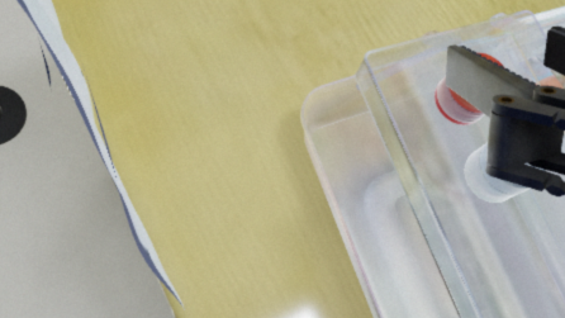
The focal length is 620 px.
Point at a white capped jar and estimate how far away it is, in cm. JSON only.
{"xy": [480, 183], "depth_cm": 34.8}
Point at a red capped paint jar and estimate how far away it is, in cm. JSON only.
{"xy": [459, 114], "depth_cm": 36.5}
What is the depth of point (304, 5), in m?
0.52
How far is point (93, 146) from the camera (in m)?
1.18
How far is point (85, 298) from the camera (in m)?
1.07
